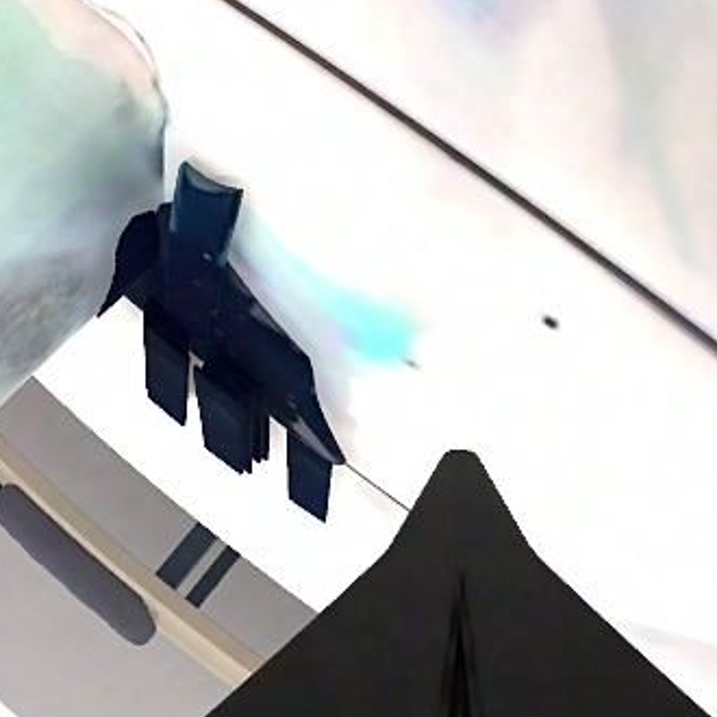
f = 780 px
Query: Quick one: depth of the spot at (18,174)?
Result: 18.4 cm.
Query: Compare the depth of the spot at (431,520) and the dark navy strip seen at (196,307); which is closer to the camera?
Result: The spot at (431,520).
Query: Say which is nearer to the lens: the spot at (31,31) or the spot at (476,633).
Result: The spot at (476,633).
Query: Depth comparison between the spot at (333,87) and the spot at (513,409): which is farther?
Result: The spot at (513,409).
Query: What's the distance to the spot at (196,98) from the camera position?
Result: 19.9 cm.
